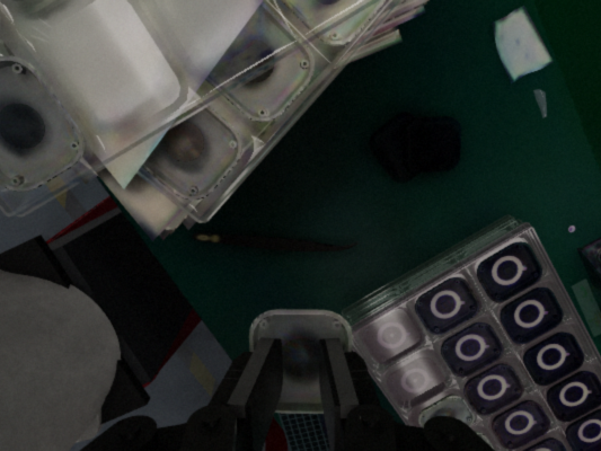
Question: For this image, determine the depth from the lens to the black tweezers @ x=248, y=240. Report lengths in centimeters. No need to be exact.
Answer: roughly 35 cm

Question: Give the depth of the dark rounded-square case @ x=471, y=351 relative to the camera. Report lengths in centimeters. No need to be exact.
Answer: roughly 33 cm

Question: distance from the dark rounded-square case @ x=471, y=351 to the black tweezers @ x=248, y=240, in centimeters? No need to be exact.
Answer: roughly 20 cm

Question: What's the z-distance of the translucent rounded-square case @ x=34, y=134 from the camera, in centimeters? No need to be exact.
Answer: roughly 16 cm

